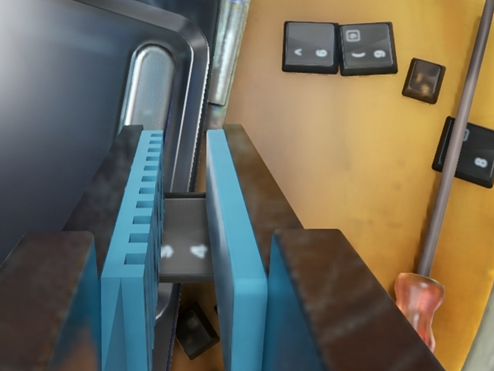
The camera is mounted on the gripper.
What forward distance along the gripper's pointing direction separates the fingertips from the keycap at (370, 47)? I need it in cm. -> ~6.7 centimeters
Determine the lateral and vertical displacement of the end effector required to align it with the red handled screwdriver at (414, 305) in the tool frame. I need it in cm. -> 6.1 centimeters right / 4.5 centimeters down
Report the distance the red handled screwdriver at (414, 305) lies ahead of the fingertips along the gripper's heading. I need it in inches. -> ~0.6 inches
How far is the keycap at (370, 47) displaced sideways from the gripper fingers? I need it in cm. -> 6.0 centimeters right
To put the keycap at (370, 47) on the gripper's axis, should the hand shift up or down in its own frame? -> up
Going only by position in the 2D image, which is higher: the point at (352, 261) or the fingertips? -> the fingertips
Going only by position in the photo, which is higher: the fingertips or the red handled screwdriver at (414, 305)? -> the fingertips
